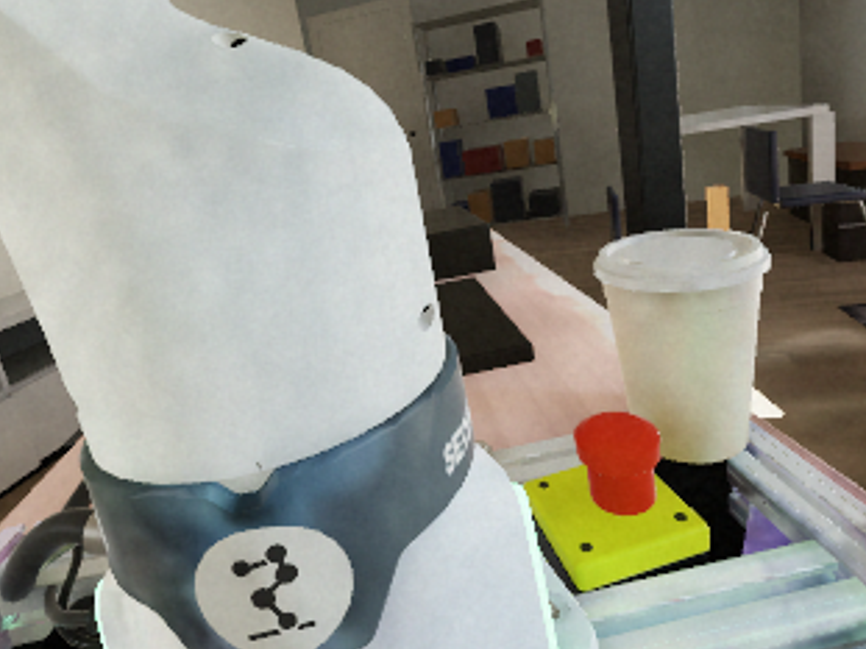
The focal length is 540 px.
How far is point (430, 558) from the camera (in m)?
0.153
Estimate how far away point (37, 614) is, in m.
0.325
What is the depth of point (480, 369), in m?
0.561
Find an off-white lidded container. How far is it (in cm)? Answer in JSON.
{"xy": [691, 349], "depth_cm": 28.2}
